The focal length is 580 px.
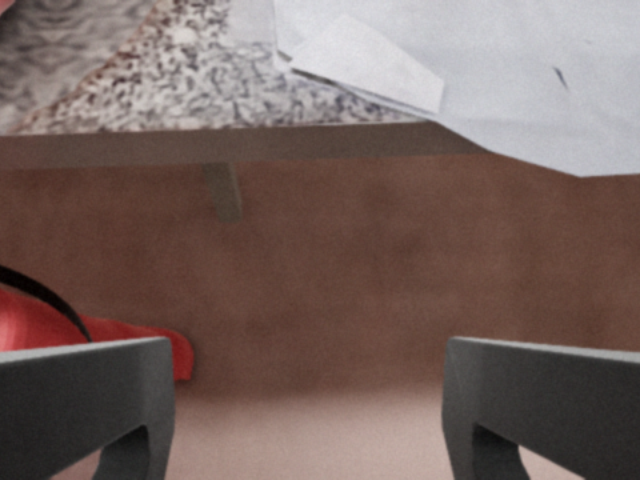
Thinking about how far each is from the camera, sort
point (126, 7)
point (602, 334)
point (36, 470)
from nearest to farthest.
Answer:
1. point (36, 470)
2. point (126, 7)
3. point (602, 334)

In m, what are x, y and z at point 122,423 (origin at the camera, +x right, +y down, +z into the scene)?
(-0.021, 0.020, 0.061)

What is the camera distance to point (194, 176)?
104.2 cm

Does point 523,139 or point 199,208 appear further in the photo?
point 199,208

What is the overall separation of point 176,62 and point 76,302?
0.779 meters

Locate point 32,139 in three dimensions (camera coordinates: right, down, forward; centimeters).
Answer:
(-13.2, -4.6, 26.3)

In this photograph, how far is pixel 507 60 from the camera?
0.279 metres

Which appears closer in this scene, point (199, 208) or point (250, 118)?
point (250, 118)

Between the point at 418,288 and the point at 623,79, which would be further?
the point at 418,288

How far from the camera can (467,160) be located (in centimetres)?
107.1

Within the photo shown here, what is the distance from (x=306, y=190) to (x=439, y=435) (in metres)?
0.461

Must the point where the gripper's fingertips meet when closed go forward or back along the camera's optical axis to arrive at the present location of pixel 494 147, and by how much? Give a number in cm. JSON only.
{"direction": "forward", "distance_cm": 17.6}

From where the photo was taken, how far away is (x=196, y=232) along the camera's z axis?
1004 millimetres

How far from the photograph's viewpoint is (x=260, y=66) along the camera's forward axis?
0.907 ft

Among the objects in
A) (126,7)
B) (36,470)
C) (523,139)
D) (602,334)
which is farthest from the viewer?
(602,334)

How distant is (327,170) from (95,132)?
80.7 cm

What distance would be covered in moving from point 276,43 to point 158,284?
75.1 cm

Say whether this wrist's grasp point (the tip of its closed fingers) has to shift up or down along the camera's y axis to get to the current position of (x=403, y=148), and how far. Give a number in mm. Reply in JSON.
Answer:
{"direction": "up", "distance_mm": 66}

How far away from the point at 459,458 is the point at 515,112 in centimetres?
22.1

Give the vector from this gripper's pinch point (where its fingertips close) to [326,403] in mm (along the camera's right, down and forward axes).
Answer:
(11, 234, 824)

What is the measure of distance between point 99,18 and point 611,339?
3.061 ft

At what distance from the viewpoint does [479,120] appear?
0.267 m

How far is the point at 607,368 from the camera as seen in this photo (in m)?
0.044

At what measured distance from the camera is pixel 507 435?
0.203ft

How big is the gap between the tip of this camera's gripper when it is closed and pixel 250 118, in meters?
0.198

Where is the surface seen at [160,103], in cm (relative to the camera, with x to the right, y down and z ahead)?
(-7.4, -6.3, 26.7)

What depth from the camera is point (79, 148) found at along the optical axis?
0.273 meters
